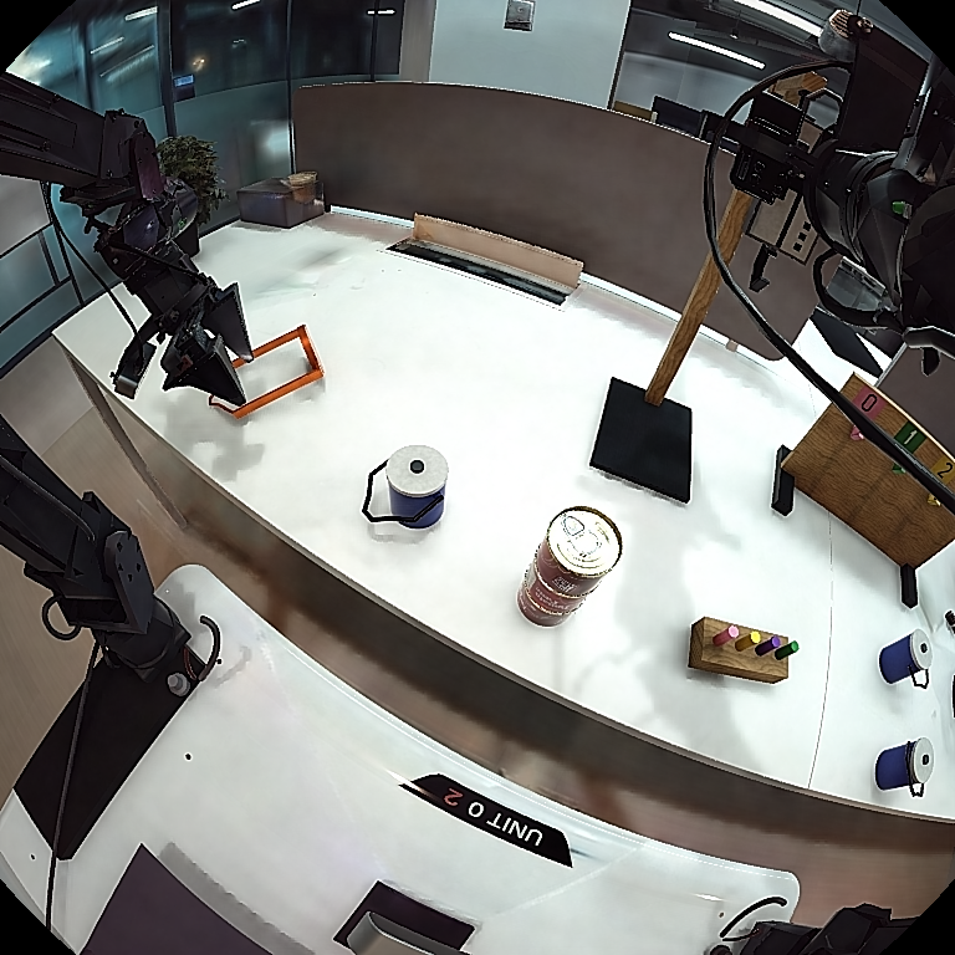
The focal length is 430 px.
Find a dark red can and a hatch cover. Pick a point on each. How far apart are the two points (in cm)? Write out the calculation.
Dark red can: at (555, 571), depth: about 27.9 cm
Hatch cover: at (450, 241), depth: about 79.0 cm
Gap in the image plane: about 55.6 cm
Depth gap = 79.0 - 27.9 = 51.1 cm
Distance = sqrt(gap in the image plane^2 + depth gap^2) = sqrt(55.6^2 + 51.1^2) = 75.5 cm
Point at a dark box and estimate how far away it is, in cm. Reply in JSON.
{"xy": [258, 204], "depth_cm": 79.4}
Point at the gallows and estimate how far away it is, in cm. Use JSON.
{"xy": [655, 453], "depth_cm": 48.1}
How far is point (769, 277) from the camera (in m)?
0.559
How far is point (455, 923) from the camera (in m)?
0.186
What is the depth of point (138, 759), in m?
0.219
